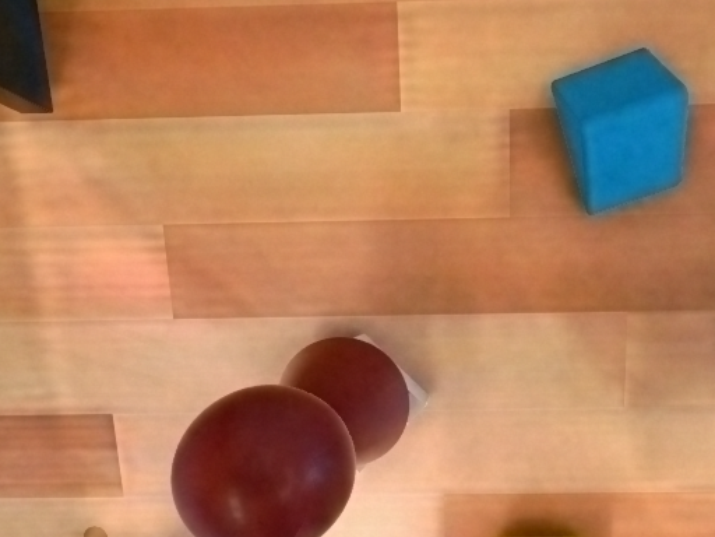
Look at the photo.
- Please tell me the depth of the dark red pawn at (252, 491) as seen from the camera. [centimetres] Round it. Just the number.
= 8
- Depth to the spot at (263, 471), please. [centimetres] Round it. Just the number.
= 8
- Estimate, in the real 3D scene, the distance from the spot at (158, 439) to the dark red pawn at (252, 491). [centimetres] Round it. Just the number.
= 11
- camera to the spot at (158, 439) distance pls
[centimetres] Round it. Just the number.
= 17
